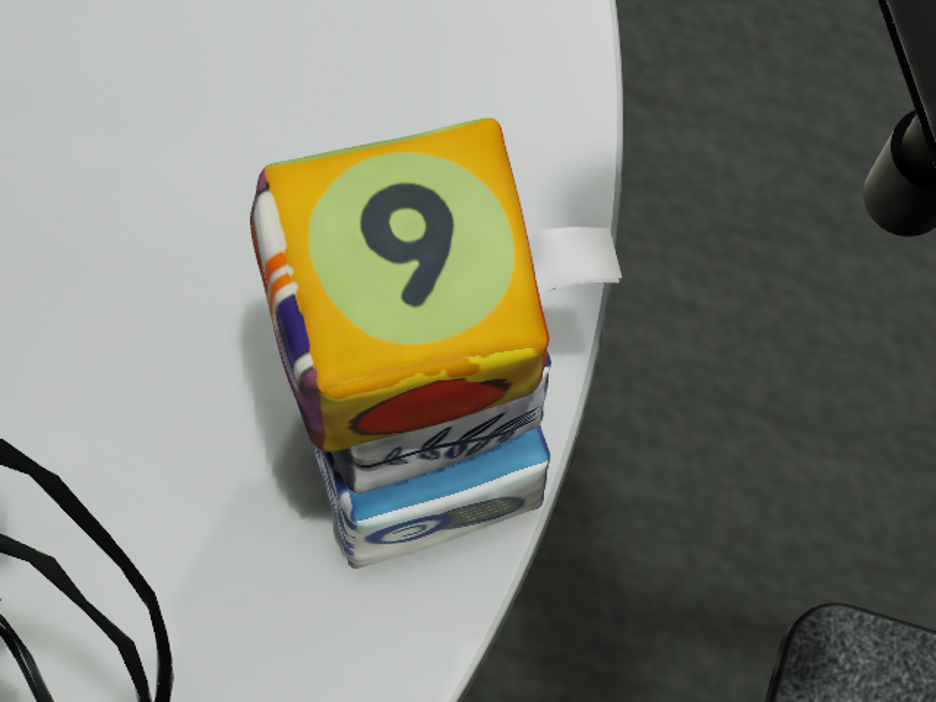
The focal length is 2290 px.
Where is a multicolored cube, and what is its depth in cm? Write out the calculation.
Position in the image: (369, 294)
Edge pixels: (366, 143), (436, 425)
Apparent size = sqrt((436 - 366)^2 + (425 - 143)^2) = 291 px
Actual size: about 9.6 cm
Depth = focal length * actual size / apparent size = 2290 * 9.6 / 291 = 75.5 cm
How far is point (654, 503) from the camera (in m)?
1.686
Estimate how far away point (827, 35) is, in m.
1.795
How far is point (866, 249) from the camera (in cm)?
174.8
